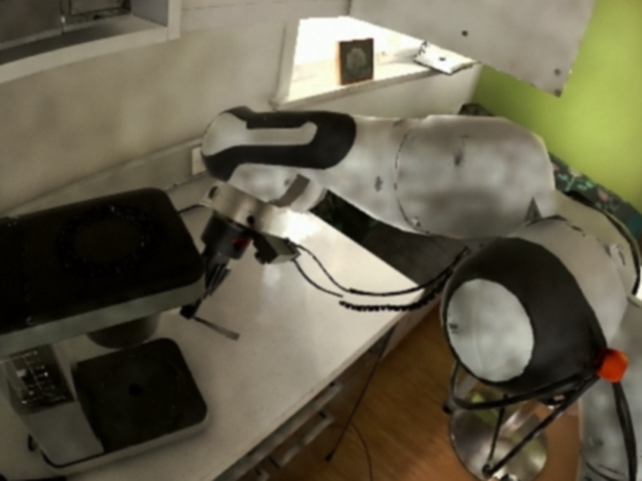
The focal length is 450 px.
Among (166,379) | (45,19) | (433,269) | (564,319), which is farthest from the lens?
(433,269)

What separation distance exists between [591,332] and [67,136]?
0.93 m

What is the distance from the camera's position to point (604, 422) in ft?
0.82

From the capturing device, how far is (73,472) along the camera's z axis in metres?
0.52

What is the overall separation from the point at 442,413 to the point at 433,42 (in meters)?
1.54

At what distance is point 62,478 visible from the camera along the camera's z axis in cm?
49.4

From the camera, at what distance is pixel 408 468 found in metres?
1.55

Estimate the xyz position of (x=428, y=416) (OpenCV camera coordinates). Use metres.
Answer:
(0.454, 0.726, 1.747)

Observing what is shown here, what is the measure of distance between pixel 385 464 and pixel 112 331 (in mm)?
1421

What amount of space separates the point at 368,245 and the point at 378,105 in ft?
1.84

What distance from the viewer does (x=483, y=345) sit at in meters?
0.26

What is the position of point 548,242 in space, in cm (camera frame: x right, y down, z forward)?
(14.9, 0.0, 27.2)

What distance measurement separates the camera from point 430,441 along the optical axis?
65.15 inches

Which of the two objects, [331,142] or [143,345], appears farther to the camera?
[143,345]

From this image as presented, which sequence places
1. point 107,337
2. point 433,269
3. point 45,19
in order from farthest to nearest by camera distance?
1. point 433,269
2. point 107,337
3. point 45,19

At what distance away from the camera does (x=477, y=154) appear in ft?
1.04

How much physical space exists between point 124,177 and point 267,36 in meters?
0.52

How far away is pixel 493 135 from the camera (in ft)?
1.04

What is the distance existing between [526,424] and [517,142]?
186.2cm

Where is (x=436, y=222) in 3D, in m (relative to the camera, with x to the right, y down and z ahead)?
(0.095, -0.015, 0.365)

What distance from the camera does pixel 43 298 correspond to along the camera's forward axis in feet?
1.17

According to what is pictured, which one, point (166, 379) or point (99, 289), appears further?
point (166, 379)

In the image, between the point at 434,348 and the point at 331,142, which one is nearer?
the point at 331,142
